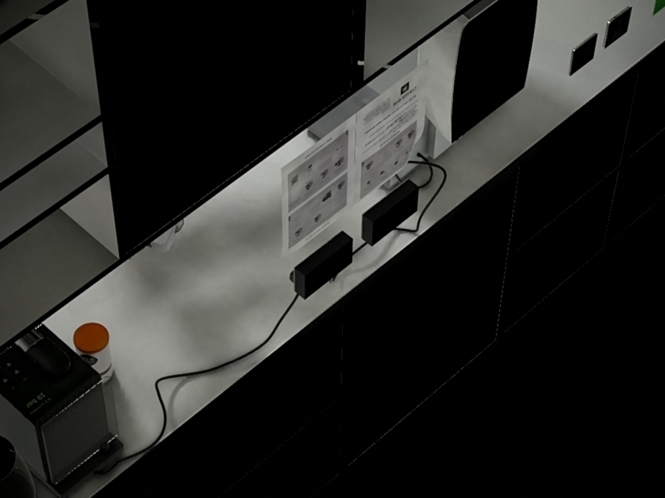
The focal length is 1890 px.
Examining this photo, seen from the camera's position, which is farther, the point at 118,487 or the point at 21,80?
the point at 118,487

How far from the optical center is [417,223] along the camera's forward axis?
432.3cm

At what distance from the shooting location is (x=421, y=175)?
175.98 inches

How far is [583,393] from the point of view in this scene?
5172 mm

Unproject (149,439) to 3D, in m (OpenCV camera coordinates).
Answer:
(-0.388, 0.404, 4.010)

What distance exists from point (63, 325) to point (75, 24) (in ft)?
4.284

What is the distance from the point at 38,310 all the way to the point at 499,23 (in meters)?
1.236

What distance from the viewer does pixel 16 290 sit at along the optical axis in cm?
340.2

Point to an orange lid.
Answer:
(88, 334)

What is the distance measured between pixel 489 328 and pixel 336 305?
888 millimetres

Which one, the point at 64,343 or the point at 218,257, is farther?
the point at 218,257

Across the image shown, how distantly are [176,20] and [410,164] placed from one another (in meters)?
1.378

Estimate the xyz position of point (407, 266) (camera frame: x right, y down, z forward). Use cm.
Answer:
(17.5, 4.0, 440.5)

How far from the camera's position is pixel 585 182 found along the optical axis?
16.140ft

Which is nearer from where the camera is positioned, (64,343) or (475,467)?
(64,343)

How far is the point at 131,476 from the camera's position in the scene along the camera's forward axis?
157.15 inches

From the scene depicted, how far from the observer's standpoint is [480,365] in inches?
205.77

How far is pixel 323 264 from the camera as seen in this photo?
13.139 feet
